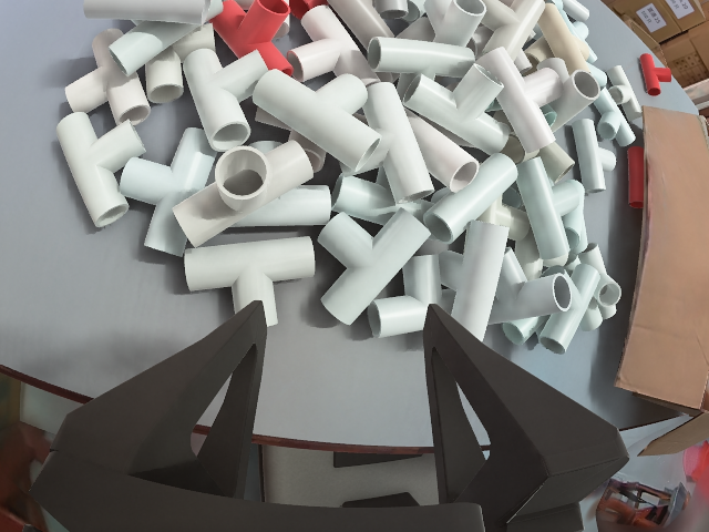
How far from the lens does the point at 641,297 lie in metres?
0.276

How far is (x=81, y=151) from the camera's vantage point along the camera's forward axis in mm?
159

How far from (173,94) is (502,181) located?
0.221 meters

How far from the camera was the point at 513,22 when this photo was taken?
0.201 meters

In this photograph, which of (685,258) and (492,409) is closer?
(492,409)

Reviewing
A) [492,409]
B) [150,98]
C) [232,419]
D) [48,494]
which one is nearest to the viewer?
[48,494]

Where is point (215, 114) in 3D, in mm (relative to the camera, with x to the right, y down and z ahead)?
(-74, -80, 169)

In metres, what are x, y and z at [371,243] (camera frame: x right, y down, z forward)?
(0.010, -0.013, 0.204)

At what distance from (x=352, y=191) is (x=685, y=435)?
50.6cm

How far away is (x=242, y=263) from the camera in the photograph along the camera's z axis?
0.187 m

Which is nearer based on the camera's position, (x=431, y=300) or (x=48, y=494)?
(x=48, y=494)

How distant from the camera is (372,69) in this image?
20.9 cm

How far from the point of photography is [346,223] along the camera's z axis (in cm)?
20.6

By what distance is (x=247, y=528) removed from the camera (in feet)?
0.119

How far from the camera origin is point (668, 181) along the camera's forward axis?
0.928 feet

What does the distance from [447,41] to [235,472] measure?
0.274m

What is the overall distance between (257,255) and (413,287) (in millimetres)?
97
